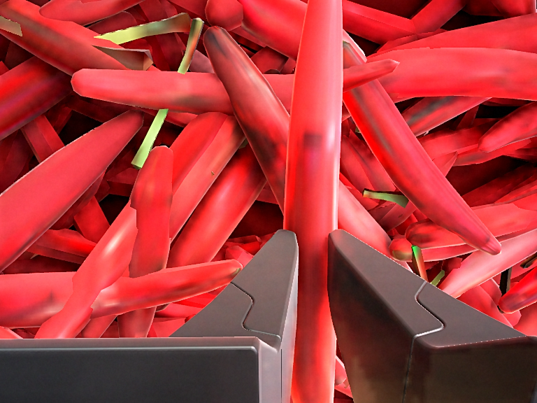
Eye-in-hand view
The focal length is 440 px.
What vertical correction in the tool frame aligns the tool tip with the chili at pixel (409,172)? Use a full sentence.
In gripper coordinates, the vertical delta from the gripper's pointing axis to the chili at pixel (409,172) is 0.2 cm up.
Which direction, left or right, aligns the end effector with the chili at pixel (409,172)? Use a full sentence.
Compared with the jaws, the chili at pixel (409,172) is off to the right.
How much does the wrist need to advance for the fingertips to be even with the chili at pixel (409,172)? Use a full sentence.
Counting only the direction the gripper points, the chili at pixel (409,172) is ahead of the jaw tips by 5.2 cm.
